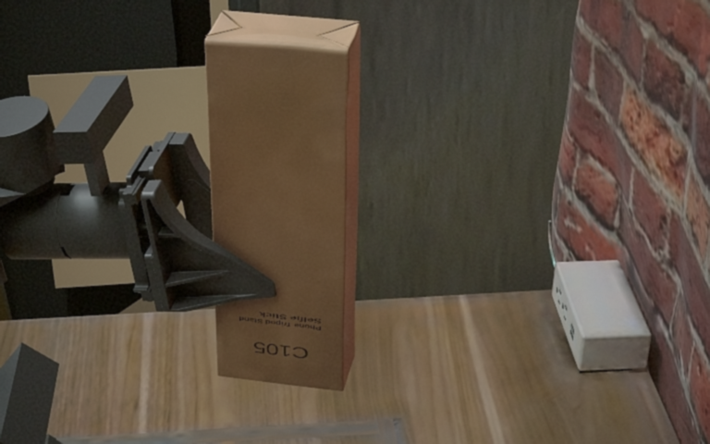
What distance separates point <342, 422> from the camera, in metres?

1.51 m.

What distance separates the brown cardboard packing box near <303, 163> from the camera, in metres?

1.06 m.

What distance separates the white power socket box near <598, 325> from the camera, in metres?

1.56 m.

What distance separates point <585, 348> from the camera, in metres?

1.55 m.

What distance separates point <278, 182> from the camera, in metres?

1.07 m.

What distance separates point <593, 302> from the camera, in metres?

1.60 m.

